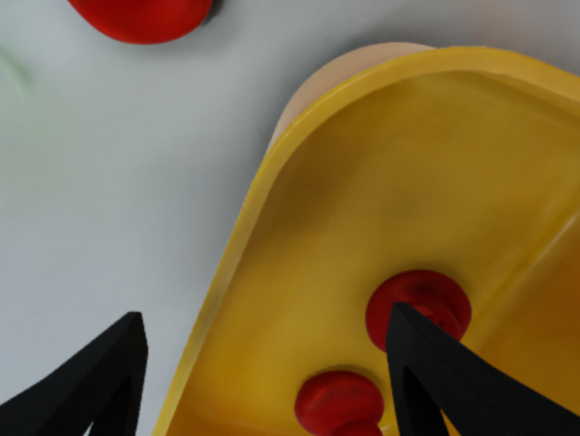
**Question:** Given the surface at (252, 200) and the red rubber duck at (348, 399), return the one farther from the camera.
**Answer:** red rubber duck at (348, 399)

**Question:** I'd like to know the distance between the surface at (313, 23) and the surface at (86, 12). Give it in centimetres. Leave out the unit.
**Answer:** 7.3

**Question:** Estimate the distance between the camera and the surface at (556, 19). Give it in centimetres. Leave out the unit.
**Answer:** 17.1

**Question:** Let me know the depth of the surface at (86, 12). Give it in centimetres. Leave out the unit.
**Answer:** 14.0

**Question:** Which has the larger distance to the camera, the surface at (313, 23) or the surface at (357, 418)?
**Answer:** surface at (357, 418)

**Question:** Tell me the distance from the camera to the surface at (58, 18). Give it in centimetres. Leave out the unit.
**Answer:** 15.6

